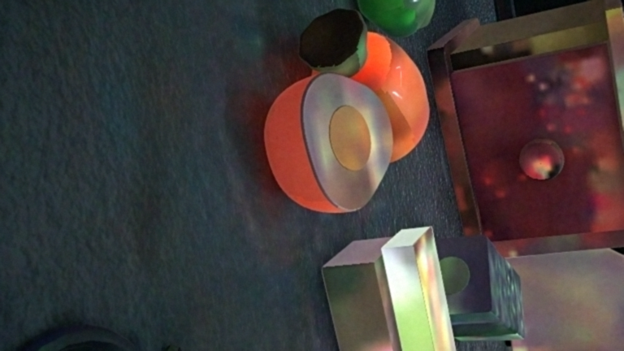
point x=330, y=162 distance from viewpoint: 215 mm
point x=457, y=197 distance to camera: 460 mm
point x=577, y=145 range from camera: 429 mm
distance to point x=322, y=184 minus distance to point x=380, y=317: -42 mm
